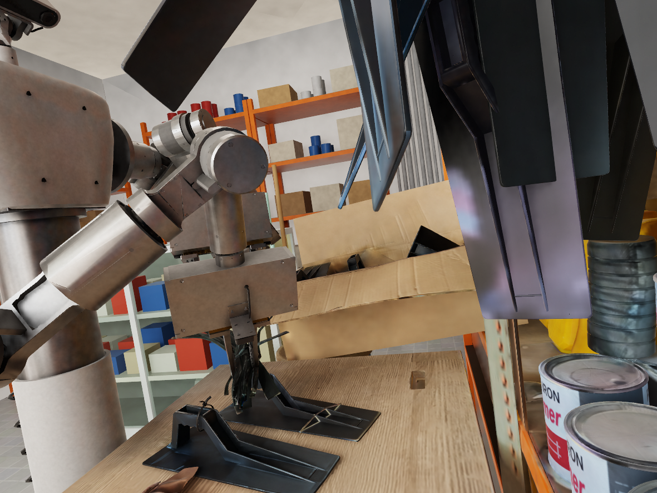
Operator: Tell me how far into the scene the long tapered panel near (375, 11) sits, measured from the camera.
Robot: 20.6 centimetres
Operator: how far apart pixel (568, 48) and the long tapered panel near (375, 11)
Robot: 19.4 centimetres
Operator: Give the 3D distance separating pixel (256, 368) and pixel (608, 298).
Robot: 46.2 centimetres
